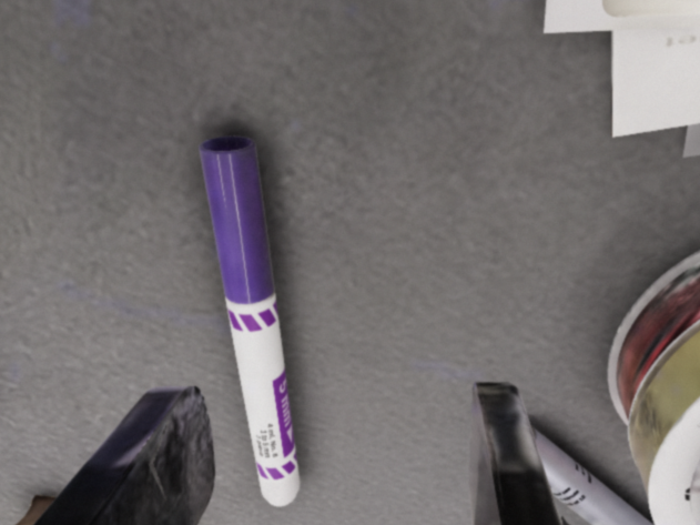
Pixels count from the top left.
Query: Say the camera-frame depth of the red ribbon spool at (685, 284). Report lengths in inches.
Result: That's 5.8 inches.
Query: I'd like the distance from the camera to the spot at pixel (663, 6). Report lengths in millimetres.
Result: 119 millimetres, roughly.
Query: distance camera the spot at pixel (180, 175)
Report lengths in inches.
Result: The camera is 6.4 inches from the spot at pixel (180, 175).
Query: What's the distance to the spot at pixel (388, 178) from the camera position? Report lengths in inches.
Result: The depth is 6.0 inches.
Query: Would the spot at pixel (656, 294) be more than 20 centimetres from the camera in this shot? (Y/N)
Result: N
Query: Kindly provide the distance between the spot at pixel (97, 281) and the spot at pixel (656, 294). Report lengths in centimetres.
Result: The distance is about 17.5 centimetres.
